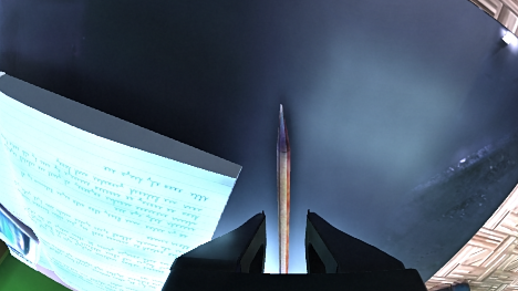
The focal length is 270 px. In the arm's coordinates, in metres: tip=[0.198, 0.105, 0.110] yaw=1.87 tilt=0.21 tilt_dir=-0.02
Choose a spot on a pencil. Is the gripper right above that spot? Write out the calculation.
Pencil: at (286, 196)
Going straight down, the gripper lands at: (288, 182)
Offset right in the image ~ -0.002 m
Offset up in the image ~ -0.010 m
Image right, in the arm's axes = (cos(yaw), sin(yaw)) = (cos(1.87), sin(1.87)) = (-0.295, 0.956)
Image up, in the arm's axes = (-sin(yaw), cos(yaw)) = (-0.956, -0.295)
Move = offset right * image right + offset up * image up = -0.002 * (-0.295, 0.956) + (-0.010) * (-0.956, -0.295) = (0.010, 0.001) m
New position = tip + move = (0.198, 0.105) + (0.010, 0.001) = (0.208, 0.106) m
Length of the move = sqrt(0.010**2 + 0.001**2) = 0.010 m
Lined up (within 0.02 m)? 0.010 < 0.02, so yes
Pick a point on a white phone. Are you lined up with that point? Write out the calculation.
White phone: at (29, 238)
Going straight down, the gripper lands at: (288, 182)
Offset right in the image ~ -0.254 m
Offset up in the image ~ -0.053 m
Image right, in the arm's axes = (cos(yaw), sin(yaw)) = (cos(1.87), sin(1.87)) = (-0.295, 0.956)
Image up, in the arm's axes = (-sin(yaw), cos(yaw)) = (-0.956, -0.295)
Move = offset right * image right + offset up * image up = -0.254 * (-0.295, 0.956) + (-0.053) * (-0.956, -0.295) = (0.126, -0.227) m
New position = tip + move = (0.198, 0.105) + (0.126, -0.227) = (0.324, -0.122) m
Length of the move = sqrt(0.126**2 + (-0.227)**2) = 0.260 m
Lined up (within 0.02 m)? 0.260 >= 0.02, so no
